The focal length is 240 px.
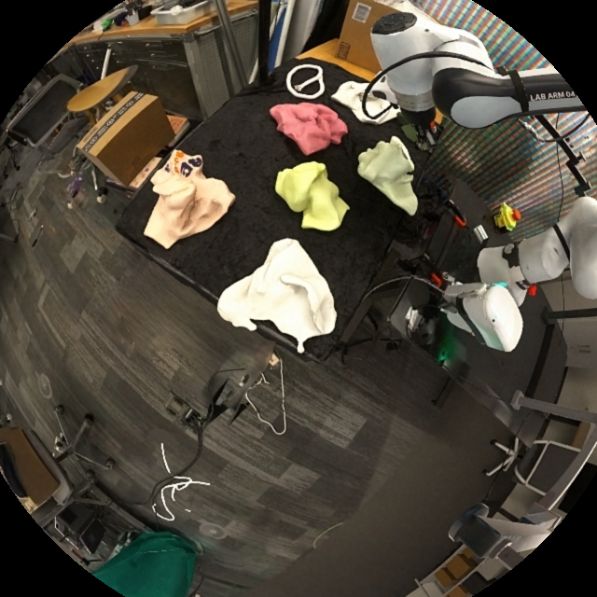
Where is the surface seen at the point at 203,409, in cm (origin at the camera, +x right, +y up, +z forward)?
(-57.2, -66.7, 125.2)

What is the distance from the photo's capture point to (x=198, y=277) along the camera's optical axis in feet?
1.510

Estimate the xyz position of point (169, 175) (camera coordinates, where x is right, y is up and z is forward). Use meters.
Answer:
(-0.276, 0.262, 0.409)

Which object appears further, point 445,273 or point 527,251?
point 445,273

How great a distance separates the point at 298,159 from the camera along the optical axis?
51.0 cm

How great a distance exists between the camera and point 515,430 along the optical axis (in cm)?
58.8

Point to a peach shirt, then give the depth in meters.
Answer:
(180, 194), 0.370 meters

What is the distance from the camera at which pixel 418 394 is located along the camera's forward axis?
1.420m

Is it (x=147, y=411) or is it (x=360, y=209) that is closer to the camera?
(x=360, y=209)

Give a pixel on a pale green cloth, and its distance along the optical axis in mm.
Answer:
[394, 177], 487 mm

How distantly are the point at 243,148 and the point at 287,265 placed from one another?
0.340m

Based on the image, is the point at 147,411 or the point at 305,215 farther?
the point at 147,411

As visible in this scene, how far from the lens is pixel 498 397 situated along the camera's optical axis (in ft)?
1.897

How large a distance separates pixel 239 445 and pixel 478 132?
2.350 meters

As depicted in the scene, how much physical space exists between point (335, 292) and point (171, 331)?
1165 mm

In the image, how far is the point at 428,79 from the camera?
215 mm

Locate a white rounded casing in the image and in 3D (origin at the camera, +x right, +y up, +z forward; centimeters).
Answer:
(493, 313), at (37.0, -2.9, 34.3)

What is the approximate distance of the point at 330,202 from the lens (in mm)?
454

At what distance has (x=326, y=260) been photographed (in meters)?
0.492

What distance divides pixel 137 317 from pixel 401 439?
1.958 m

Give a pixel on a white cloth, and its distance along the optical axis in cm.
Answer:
[307, 314], 43.7 cm

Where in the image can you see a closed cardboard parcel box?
[136,142]

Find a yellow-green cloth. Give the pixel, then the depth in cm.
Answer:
(306, 196), 42.6 cm
